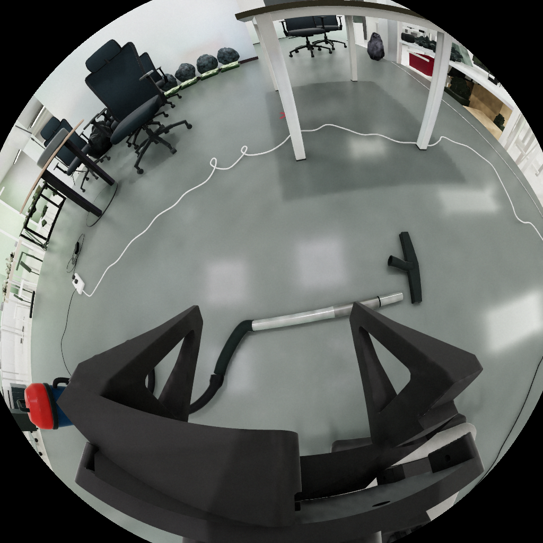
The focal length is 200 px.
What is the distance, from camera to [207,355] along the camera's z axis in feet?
2.403

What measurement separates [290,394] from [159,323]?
0.651 meters

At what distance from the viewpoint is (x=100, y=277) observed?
1093mm

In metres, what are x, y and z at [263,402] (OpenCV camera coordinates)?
(-0.027, 0.467, 0.624)

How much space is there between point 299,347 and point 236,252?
45.7 centimetres

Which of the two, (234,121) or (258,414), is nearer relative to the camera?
(258,414)

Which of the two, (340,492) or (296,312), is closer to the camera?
(340,492)

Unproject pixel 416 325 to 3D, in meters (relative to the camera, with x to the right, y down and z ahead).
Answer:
(0.510, 0.191, 0.575)

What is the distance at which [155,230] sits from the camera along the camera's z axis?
3.439 ft

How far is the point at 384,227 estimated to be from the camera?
0.719m

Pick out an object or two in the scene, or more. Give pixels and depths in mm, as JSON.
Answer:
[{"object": "black vacuum hose", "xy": [199, 402], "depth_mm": 605}, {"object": "black floor nozzle", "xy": [410, 268], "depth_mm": 611}, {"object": "silver metal vacuum wand", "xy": [331, 311], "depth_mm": 638}]

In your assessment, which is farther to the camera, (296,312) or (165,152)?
(165,152)

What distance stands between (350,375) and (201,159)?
1434 millimetres

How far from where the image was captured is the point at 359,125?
94.7 cm

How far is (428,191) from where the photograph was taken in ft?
2.335

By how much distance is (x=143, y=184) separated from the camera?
1288 mm

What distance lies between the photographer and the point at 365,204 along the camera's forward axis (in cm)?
77.2

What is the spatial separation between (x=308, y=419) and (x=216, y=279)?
653mm
